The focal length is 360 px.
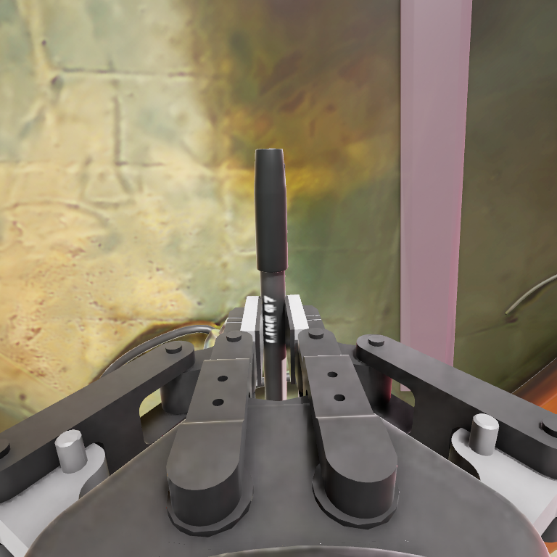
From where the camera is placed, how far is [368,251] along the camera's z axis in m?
0.214

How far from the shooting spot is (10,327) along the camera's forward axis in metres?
0.221

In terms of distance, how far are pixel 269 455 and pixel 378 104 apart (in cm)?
18.2

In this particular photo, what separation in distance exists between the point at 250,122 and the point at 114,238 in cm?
10.0

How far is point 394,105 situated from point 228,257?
0.122 m

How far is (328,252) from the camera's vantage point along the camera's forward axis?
0.701 feet

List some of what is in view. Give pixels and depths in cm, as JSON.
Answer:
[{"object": "purple ruler", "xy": [435, 244], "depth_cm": 21.1}, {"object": "black marker cap", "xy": [265, 199], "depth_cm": 13.6}]

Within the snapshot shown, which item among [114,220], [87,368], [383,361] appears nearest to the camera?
[383,361]

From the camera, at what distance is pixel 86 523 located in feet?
0.193

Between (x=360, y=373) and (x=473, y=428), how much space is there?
0.036m

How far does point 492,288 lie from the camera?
0.225 m

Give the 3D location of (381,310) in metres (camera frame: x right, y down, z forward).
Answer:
(0.065, 0.020, 0.227)

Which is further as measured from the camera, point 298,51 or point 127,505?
point 298,51

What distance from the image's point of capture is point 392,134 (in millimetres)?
195

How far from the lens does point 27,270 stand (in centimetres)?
21.0

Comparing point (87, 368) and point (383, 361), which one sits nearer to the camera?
point (383, 361)

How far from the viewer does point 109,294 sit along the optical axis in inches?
8.52

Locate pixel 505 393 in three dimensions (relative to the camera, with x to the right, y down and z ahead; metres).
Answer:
(0.055, 0.028, 0.087)
